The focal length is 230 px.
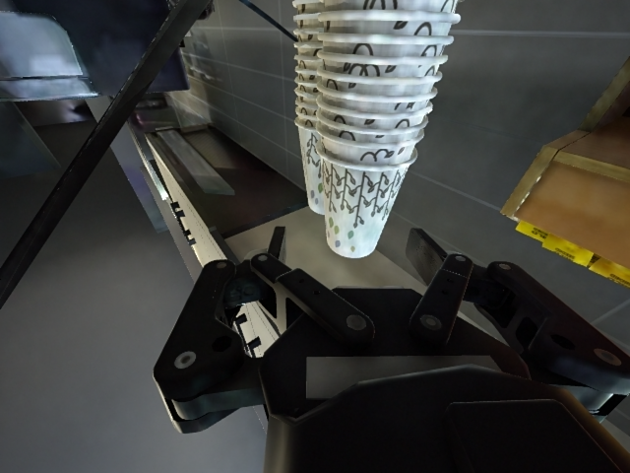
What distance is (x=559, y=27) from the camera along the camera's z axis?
25.2 centimetres

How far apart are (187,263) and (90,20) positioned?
60.10 inches

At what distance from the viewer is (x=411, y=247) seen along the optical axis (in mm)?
155

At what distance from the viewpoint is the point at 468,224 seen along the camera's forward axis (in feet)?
1.344

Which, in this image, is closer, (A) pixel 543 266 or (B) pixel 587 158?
(B) pixel 587 158

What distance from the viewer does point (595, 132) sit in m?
0.161

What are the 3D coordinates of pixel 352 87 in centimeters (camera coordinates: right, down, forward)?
(2.4, -9.6, 14.8)

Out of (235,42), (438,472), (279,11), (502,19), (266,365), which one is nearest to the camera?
(438,472)

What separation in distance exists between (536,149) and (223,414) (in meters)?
0.430

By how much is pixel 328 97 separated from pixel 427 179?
1.113 ft

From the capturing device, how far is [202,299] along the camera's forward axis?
0.285 ft

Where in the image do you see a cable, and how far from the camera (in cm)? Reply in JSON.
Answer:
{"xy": [260, 11], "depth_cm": 31.0}

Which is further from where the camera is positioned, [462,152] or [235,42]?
[235,42]

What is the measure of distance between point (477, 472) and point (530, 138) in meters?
0.415

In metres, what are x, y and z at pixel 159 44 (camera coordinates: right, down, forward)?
(-0.009, -0.012, 0.014)

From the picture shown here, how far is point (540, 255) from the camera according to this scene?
1.128 ft

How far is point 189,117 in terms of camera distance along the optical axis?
168.9cm

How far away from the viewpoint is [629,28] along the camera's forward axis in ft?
0.724
